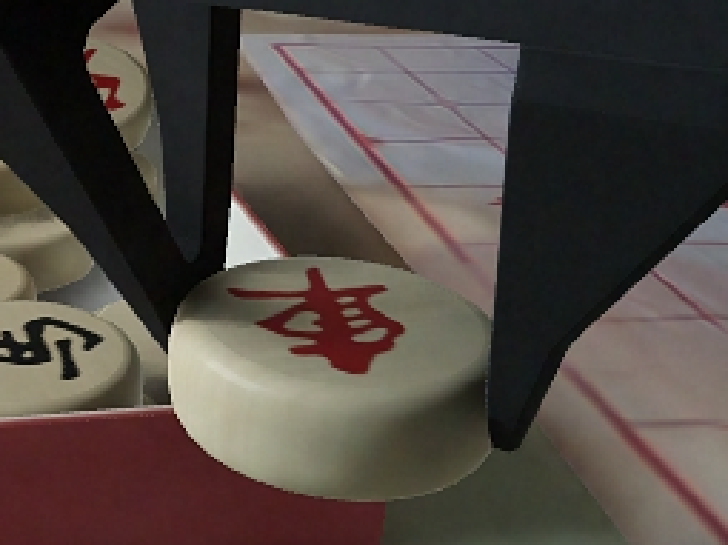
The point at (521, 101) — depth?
around 99 mm

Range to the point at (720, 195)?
around 102 mm

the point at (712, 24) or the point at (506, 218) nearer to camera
the point at (712, 24)

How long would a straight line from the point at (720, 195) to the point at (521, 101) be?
around 17 mm

